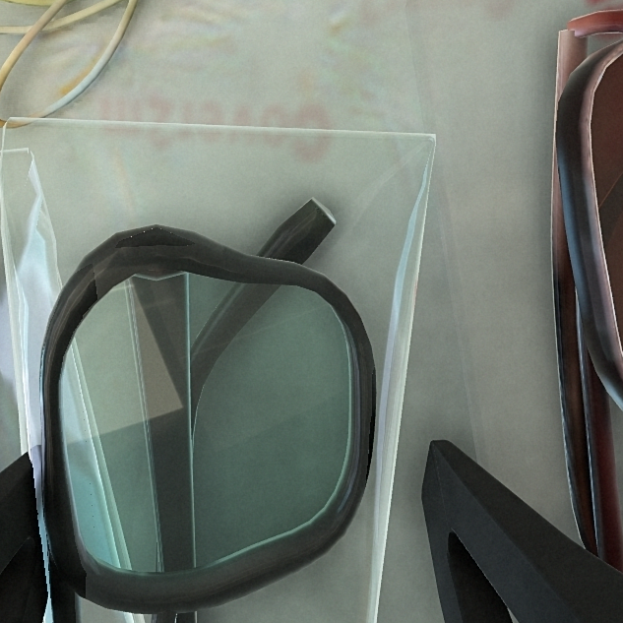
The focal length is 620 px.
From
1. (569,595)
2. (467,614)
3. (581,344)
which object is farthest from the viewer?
(581,344)

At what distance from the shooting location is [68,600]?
0.100 meters

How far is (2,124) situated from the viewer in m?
0.116

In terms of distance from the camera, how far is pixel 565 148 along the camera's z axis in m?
0.086

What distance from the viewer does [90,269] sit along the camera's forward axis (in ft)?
0.283

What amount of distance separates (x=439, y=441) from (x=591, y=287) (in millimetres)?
36

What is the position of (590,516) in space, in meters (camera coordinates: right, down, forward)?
(0.053, 0.039, 0.127)

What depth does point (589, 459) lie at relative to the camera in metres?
0.124

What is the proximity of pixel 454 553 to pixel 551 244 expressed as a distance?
2.21 inches

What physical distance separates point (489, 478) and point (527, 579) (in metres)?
0.020

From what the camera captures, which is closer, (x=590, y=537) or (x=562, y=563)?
(x=562, y=563)

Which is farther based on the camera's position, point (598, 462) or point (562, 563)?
point (598, 462)

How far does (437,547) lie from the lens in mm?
106

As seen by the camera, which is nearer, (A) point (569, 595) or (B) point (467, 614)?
(A) point (569, 595)

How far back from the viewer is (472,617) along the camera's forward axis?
9.6 cm

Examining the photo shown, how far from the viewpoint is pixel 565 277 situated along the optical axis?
11.6 centimetres

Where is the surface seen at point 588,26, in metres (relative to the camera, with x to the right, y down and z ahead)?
(0.041, -0.043, 0.097)

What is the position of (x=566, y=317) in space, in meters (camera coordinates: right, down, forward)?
(0.046, 0.001, 0.118)

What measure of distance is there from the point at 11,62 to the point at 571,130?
9.8cm

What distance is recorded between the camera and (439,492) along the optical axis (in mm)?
105

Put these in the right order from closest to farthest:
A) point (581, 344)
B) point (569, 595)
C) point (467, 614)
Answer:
point (569, 595), point (467, 614), point (581, 344)

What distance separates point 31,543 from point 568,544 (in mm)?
76

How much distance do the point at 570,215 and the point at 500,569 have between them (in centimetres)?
4.7
